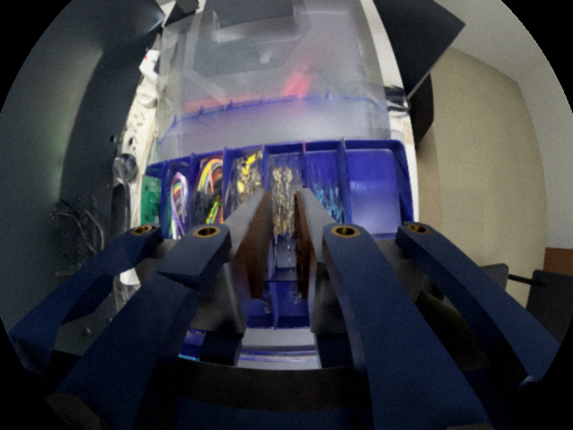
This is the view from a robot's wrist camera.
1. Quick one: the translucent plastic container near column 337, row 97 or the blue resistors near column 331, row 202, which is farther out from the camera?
translucent plastic container
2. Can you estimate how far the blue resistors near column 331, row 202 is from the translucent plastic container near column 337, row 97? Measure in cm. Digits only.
12.8
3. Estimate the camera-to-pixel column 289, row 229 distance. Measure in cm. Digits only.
16.9
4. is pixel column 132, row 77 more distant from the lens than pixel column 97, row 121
Yes.
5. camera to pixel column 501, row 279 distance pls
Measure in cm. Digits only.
50.4
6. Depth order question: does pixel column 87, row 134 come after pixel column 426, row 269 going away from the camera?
Yes.
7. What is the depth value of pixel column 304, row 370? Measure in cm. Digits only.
1.8
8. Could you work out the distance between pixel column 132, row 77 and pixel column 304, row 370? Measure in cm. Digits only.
42.7
